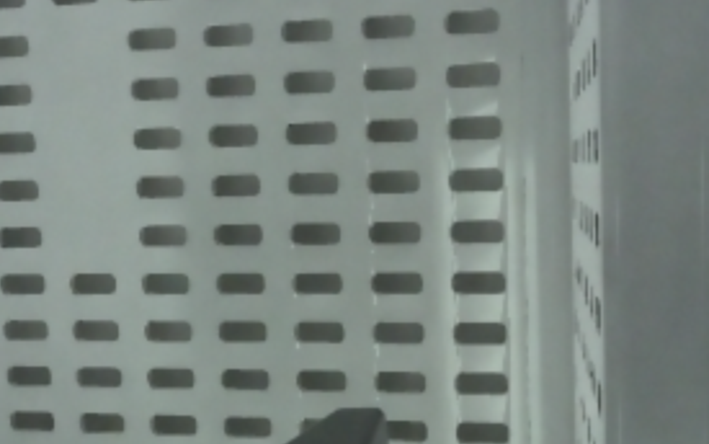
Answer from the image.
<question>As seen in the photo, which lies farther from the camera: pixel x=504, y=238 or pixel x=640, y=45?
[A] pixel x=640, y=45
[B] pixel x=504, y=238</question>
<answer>[B]</answer>
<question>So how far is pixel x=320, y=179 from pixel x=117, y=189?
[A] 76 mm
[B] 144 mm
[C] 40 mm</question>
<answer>[C]</answer>
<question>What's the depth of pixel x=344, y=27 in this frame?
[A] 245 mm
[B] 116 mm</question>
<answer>[A]</answer>
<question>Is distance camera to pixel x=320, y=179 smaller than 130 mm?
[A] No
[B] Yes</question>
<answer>[A]</answer>
